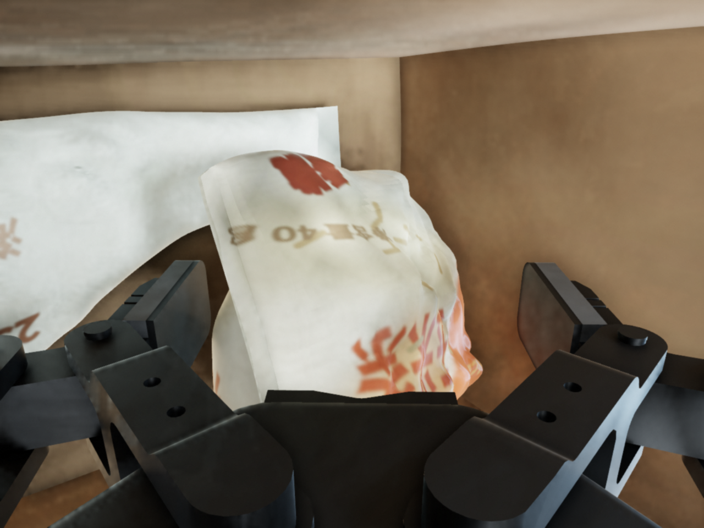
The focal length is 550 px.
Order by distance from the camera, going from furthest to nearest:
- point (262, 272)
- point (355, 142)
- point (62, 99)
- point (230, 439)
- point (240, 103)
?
point (355, 142), point (240, 103), point (62, 99), point (262, 272), point (230, 439)

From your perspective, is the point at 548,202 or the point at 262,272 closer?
the point at 262,272

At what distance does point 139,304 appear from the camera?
118 millimetres

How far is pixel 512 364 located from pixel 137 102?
142 mm

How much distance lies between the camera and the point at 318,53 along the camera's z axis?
159 millimetres

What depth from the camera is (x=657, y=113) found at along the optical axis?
0.423 ft

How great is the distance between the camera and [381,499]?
0.067 meters

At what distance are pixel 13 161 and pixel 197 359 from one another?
0.085 meters

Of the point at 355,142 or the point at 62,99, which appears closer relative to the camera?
the point at 62,99

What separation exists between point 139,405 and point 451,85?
146mm

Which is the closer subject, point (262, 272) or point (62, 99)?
point (262, 272)

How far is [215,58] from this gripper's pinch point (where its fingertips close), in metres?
0.077

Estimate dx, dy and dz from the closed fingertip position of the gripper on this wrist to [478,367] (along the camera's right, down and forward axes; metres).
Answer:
(0.037, 0.027, 0.021)

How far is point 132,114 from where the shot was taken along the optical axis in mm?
139

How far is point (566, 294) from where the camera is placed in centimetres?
12.2

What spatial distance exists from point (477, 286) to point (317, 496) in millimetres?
134

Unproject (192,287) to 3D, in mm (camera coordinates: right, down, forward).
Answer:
(-40, 6, 137)

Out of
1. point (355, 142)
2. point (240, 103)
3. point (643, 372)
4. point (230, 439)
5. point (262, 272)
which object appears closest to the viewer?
point (230, 439)

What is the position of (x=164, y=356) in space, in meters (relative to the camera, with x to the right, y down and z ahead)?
(-0.030, 0.015, 0.087)

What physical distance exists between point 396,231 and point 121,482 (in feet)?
0.307

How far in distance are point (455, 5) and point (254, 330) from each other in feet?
0.251

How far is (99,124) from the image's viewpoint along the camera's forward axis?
0.132 m

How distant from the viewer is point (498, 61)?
0.536 feet

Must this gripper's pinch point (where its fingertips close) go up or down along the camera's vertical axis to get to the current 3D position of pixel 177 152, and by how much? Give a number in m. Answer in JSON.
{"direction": "up", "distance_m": 0.036}

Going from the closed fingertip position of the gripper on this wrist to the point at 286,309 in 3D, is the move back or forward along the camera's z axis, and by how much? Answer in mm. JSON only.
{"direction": "back", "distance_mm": 31}

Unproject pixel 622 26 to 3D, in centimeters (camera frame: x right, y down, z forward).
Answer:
(5.8, -5.1, 11.7)

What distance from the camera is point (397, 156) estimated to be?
8.29 inches
